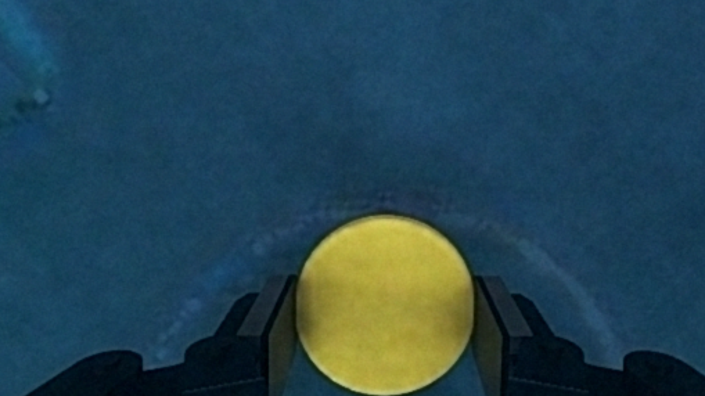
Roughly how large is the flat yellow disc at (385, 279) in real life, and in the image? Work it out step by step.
Real size ≈ 4.9 cm
Edge pixels: (385, 214), (385, 395)
Size in the image = 395 − 214 = 181 px
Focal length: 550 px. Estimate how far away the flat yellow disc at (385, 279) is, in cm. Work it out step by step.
Distance from the camera = focal length × real size / size in the image = 550 × 4.9 / 181 = 14.9 cm
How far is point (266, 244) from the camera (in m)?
0.231
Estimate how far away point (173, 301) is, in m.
0.231
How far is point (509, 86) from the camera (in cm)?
22.9
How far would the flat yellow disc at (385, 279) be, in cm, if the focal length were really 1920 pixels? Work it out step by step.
Distance from the camera = focal length × real size / size in the image = 1920 × 4.9 / 181 = 52.0 cm
